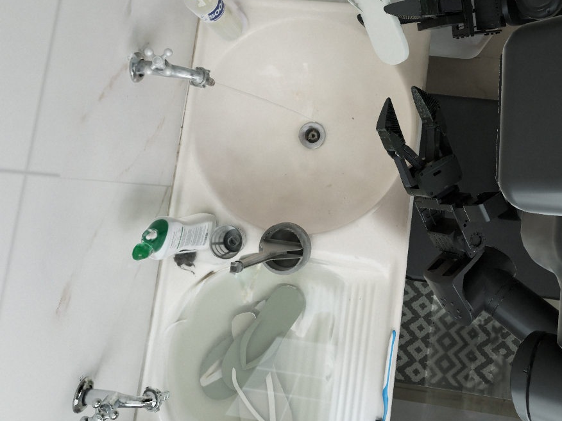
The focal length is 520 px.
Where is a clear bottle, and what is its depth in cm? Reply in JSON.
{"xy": [216, 18], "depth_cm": 97.5}
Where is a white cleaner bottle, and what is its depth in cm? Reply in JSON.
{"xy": [200, 227], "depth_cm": 96.9}
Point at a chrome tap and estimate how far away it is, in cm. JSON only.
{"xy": [152, 403], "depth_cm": 79.5}
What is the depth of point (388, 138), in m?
0.80
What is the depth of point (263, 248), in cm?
88.6
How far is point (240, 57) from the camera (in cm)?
114.5
